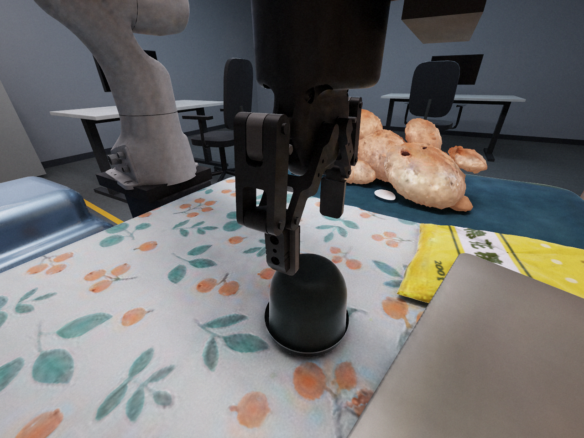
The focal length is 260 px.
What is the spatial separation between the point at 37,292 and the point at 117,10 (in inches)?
17.08

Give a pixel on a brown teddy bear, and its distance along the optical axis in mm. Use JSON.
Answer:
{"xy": [424, 168], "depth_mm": 477}

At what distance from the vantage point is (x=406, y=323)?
0.263m

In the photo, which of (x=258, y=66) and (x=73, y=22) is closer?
(x=258, y=66)

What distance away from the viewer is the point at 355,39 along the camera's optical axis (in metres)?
0.121

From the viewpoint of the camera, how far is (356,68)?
12.7cm

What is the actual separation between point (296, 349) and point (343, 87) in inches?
8.23

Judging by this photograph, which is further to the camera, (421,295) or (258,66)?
(421,295)

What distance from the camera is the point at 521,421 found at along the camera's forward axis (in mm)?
151

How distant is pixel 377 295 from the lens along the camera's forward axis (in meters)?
0.297

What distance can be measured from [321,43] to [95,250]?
1.365 feet

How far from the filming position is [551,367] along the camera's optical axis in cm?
17.8

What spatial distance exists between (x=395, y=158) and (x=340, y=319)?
385 mm

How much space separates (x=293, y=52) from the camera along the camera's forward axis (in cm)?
12.3

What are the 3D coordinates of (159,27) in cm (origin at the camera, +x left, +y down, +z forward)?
(25.0, -36.3, 48.4)

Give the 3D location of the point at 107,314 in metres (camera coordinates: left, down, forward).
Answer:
(0.199, 0.103, 0.275)

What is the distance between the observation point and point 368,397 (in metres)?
0.202
